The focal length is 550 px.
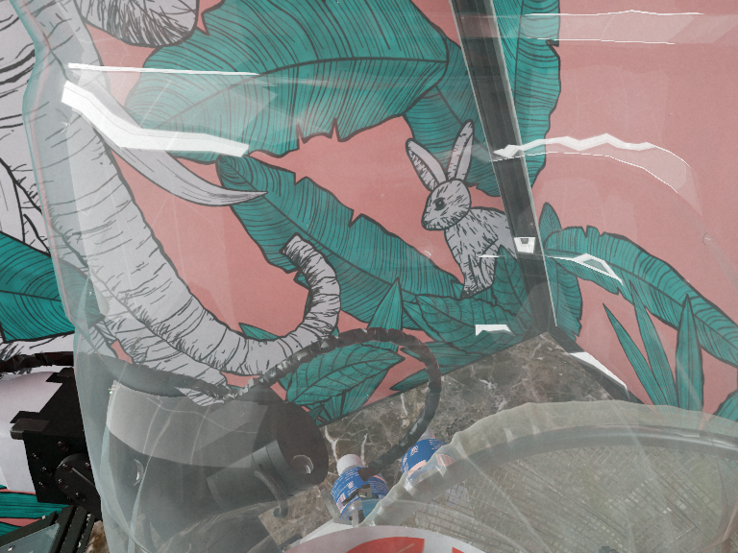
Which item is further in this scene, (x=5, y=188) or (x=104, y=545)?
(x=104, y=545)

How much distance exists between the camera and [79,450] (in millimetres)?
317

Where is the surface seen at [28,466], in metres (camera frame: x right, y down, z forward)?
(-0.201, 0.112, 0.322)

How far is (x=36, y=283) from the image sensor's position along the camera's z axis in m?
0.687

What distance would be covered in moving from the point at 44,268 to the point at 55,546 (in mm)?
398

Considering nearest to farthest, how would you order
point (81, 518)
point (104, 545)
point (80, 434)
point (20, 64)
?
1. point (80, 434)
2. point (20, 64)
3. point (104, 545)
4. point (81, 518)

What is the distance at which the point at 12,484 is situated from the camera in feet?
1.084

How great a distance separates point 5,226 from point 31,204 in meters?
0.042

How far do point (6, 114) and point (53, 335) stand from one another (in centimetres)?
28.2

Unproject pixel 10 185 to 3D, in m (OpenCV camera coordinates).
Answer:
(-0.418, -0.106, 0.635)

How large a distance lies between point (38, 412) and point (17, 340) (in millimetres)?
466

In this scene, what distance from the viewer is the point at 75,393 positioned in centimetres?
34.5

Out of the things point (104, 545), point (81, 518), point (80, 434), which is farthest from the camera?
point (81, 518)

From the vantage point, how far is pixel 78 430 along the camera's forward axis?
31.8 cm

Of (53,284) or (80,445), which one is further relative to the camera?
(53,284)

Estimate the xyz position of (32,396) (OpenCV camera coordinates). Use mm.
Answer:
(-209, 75, 339)

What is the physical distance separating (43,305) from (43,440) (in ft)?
1.487

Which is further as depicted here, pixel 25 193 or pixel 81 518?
pixel 81 518

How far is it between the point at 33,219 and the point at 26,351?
0.188 m

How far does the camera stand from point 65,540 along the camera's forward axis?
30.21 inches

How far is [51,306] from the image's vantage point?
703 mm

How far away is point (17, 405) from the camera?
33.1 cm

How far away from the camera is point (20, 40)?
1.906ft
